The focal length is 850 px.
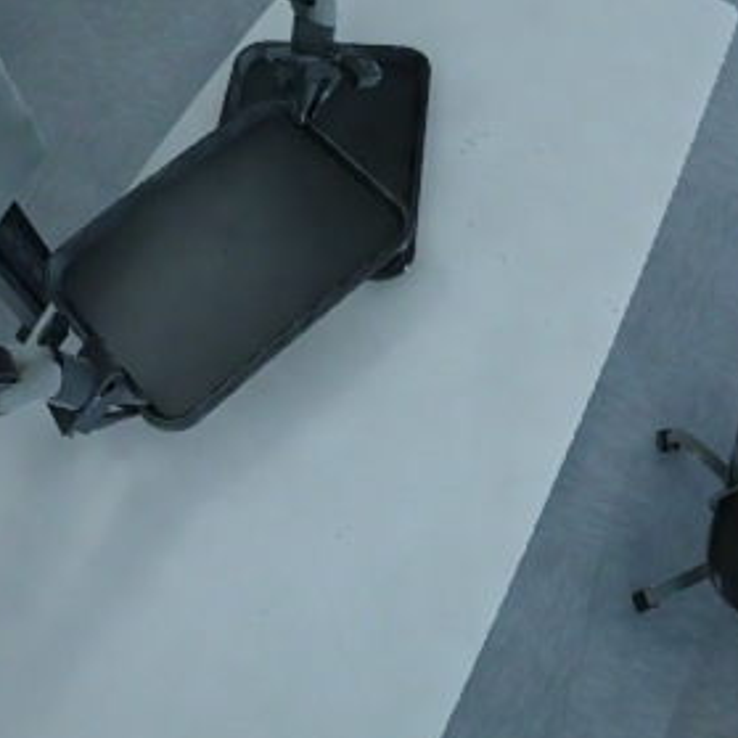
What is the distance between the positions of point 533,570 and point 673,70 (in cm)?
101.3

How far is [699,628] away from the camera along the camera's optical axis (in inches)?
64.18

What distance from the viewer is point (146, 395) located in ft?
3.256

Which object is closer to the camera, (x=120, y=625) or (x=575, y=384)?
(x=120, y=625)

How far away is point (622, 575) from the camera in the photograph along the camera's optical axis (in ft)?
5.519

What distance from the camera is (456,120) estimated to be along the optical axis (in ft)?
4.037

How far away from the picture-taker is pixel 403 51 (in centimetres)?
126.1

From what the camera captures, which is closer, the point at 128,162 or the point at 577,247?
the point at 577,247

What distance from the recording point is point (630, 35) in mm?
1291

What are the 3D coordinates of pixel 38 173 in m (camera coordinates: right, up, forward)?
(-0.882, 0.510, 2.115)

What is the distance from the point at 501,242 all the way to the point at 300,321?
1.060ft

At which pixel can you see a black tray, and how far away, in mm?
[297, 231], 1066 mm

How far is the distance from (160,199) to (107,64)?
55.00 inches

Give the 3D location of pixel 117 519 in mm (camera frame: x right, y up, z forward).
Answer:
(-317, -186, 1030)

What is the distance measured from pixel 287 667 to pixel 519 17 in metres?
1.048

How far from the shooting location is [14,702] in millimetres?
948

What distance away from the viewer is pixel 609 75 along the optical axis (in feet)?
4.129
